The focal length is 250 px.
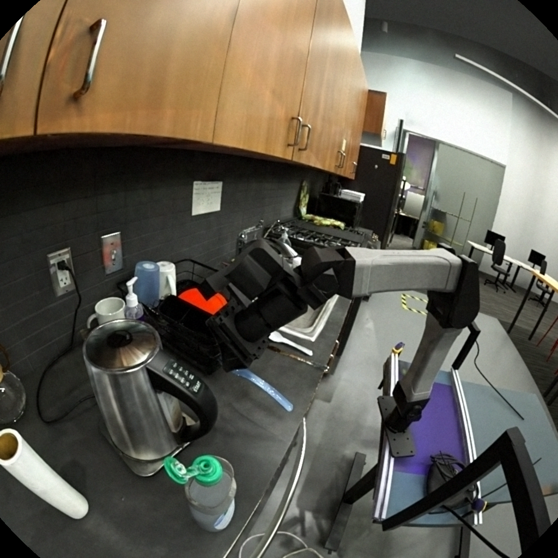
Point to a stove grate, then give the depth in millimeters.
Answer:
(307, 232), 1654 millimeters

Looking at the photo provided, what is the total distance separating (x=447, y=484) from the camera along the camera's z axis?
0.204 meters

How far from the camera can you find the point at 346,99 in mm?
1311

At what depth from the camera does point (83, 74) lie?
165 mm

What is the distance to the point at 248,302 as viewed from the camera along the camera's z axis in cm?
39.1

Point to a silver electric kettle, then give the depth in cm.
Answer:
[141, 383], 27.0 cm

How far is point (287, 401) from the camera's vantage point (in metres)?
0.436

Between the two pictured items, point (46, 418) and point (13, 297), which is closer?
point (46, 418)

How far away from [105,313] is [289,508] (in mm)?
1162

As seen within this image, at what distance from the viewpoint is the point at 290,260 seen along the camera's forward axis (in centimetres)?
135.7

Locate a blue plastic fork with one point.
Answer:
[244, 372]

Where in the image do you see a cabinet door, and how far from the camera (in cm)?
(272, 72), 52.5 cm

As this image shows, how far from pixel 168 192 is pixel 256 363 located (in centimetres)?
59.3

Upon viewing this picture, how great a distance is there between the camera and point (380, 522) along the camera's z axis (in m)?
0.320

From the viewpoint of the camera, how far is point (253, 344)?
0.392 metres

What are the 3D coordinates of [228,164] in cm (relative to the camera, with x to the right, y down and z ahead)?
(-21.4, -48.0, 97.6)

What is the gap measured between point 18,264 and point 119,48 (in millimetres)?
476

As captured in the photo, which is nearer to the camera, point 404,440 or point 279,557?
point 404,440

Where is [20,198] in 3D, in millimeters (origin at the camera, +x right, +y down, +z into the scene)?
(-536, -167, 307)

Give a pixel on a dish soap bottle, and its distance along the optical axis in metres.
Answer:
(207, 504), 0.173 metres

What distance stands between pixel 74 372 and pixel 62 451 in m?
0.222

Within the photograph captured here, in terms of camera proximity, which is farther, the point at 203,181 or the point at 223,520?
the point at 203,181
